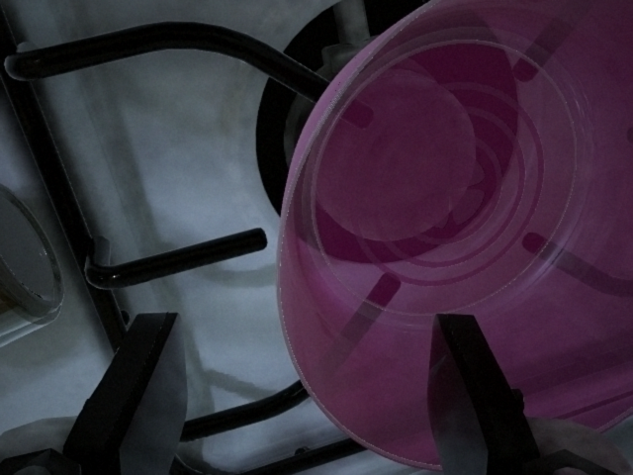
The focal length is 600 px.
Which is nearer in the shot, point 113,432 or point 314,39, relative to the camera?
point 113,432

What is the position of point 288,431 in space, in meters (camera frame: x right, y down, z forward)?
(-0.012, 0.080, 0.248)

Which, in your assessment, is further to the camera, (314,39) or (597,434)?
(314,39)

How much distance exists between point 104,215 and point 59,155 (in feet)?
0.079

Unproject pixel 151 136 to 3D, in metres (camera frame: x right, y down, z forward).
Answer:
(-0.055, -0.034, 0.202)

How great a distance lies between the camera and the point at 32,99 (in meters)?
0.166

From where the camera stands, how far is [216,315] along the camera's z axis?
23.3cm

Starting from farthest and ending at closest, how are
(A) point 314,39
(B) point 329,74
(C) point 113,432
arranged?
(A) point 314,39
(B) point 329,74
(C) point 113,432

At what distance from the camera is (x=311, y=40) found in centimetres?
25.6

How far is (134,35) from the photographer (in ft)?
0.461

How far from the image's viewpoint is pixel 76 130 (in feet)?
0.610

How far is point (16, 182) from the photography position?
0.569ft

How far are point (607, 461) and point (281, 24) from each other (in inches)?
6.33

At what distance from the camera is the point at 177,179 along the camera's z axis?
209 millimetres

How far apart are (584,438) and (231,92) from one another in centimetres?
15.6

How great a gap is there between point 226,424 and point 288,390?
22mm

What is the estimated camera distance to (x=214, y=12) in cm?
19.2

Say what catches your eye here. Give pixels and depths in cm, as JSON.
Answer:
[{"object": "burner grate", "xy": [143, 37], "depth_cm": 14.1}]
